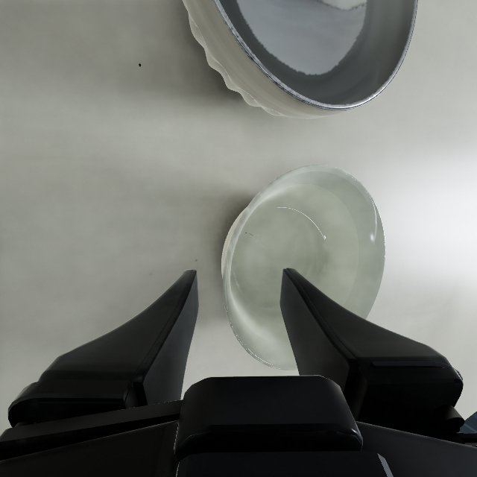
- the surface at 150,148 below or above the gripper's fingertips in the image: above
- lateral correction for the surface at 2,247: left
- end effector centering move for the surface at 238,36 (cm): left by 0, up by 11
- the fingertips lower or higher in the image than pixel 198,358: higher
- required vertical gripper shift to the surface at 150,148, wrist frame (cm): up by 6
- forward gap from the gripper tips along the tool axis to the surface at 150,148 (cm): 5
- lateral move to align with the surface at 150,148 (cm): left by 5
